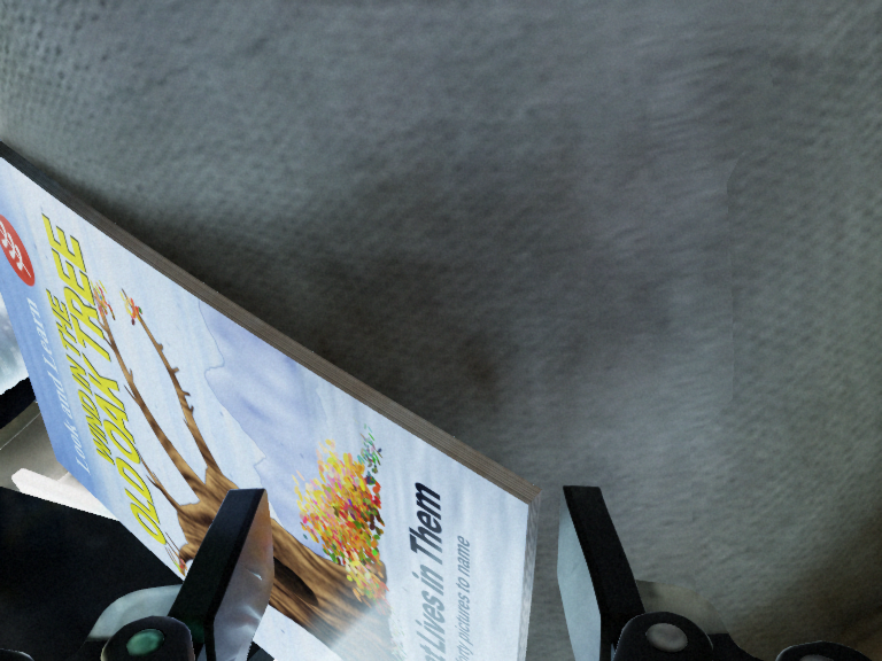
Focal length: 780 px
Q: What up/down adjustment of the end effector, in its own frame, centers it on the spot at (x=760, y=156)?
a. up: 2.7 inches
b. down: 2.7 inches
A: a
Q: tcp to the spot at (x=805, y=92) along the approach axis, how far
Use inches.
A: 0.6 inches
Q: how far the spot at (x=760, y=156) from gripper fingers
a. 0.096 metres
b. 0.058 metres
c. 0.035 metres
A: a
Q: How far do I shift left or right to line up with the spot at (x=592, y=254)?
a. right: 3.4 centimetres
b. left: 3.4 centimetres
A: a
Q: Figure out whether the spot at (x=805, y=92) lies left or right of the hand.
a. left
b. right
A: b
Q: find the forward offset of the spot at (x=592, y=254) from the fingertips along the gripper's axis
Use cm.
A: 1.5 centimetres
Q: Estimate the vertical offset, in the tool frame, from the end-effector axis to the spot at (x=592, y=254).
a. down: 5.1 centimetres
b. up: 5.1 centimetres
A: b
